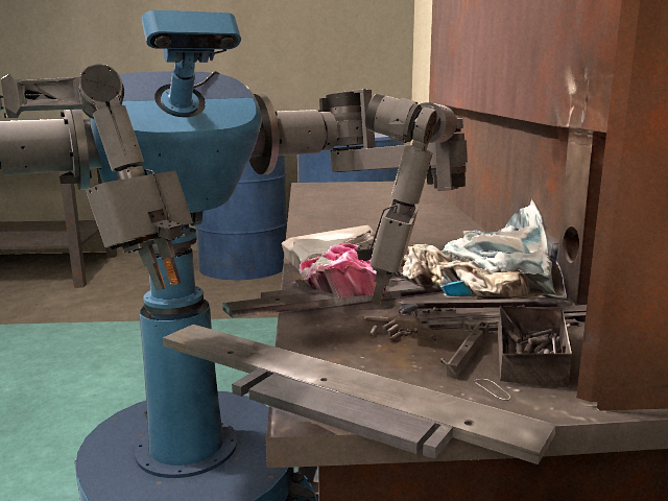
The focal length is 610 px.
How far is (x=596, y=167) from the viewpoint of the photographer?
1063mm

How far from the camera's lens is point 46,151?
3.471ft

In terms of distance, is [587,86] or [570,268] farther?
[570,268]

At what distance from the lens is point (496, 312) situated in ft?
3.53

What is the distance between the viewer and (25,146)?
40.99 inches

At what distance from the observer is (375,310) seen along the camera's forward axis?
1.11 metres

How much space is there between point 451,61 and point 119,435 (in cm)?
147.1

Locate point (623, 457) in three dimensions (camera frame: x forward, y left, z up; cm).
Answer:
(77.3, -36.8, -26.3)

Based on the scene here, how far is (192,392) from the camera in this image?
141.1 centimetres

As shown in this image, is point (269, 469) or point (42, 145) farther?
point (269, 469)

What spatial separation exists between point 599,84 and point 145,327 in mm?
1039

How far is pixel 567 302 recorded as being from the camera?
1.15m

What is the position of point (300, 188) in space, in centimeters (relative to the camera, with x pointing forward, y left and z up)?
(235.0, 13.1, 24.0)

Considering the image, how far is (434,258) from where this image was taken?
1.23m

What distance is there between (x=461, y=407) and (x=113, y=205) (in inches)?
20.70

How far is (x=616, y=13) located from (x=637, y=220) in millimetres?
387

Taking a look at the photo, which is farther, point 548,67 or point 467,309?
point 548,67

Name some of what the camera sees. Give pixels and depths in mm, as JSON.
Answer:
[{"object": "grey tool tray", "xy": [539, 375], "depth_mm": 837}, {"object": "light blue cloth", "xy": [526, 248], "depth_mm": 1247}, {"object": "beige cloth", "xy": [453, 268], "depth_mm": 1206}, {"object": "long grey steel plate", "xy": [529, 443], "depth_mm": 682}]
